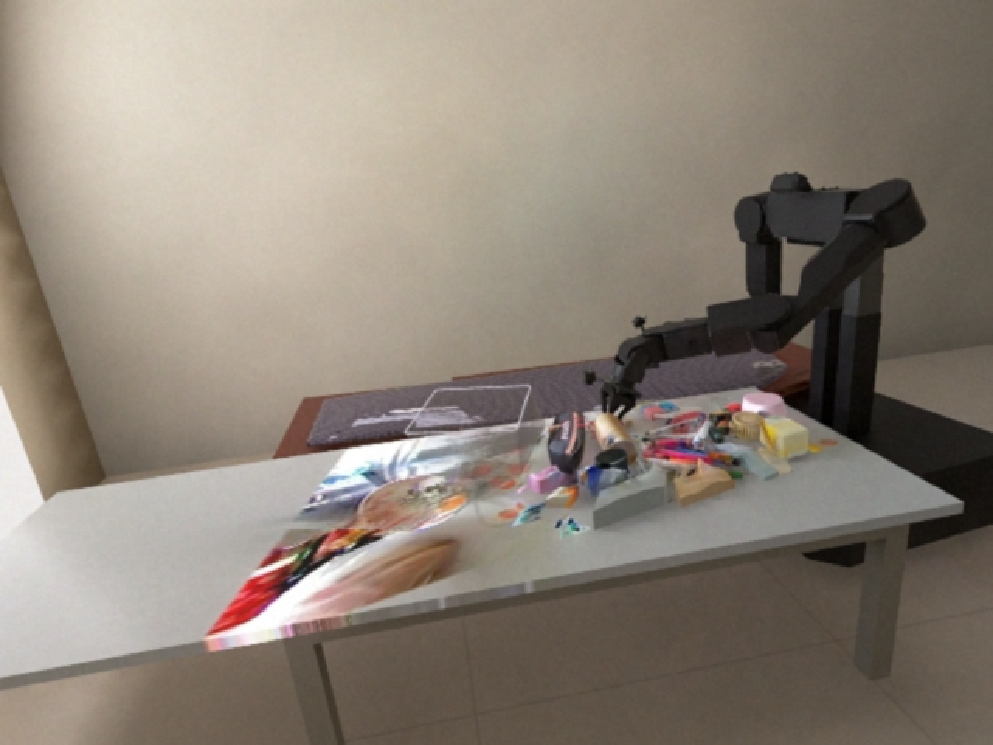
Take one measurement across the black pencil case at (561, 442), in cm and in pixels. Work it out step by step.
Physical span ~ 8.7 cm
Edges: (548, 442), (586, 442)
Apparent span = 586 - 548 = 38 px
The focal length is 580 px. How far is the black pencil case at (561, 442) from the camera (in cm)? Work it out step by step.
Depth = focal length * physical span / apparent span = 580 * 8.7 / 38 = 132.8 cm
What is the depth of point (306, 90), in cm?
220.7
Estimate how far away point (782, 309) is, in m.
1.231
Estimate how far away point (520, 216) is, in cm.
245.6
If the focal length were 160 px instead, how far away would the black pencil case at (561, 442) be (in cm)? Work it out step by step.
Depth = focal length * physical span / apparent span = 160 * 8.7 / 38 = 36.6 cm
